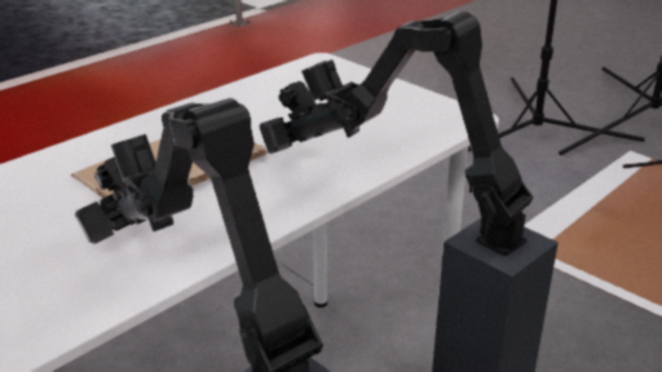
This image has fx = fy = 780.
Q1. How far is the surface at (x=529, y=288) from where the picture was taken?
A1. Approximately 4.4 ft.

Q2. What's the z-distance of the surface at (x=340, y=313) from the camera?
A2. Approximately 7.9 ft.

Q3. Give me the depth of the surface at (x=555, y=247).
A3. Approximately 4.4 ft.

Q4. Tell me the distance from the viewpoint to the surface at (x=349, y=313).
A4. Approximately 7.9 ft.

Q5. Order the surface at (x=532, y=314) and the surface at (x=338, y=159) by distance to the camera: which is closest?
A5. The surface at (x=532, y=314).

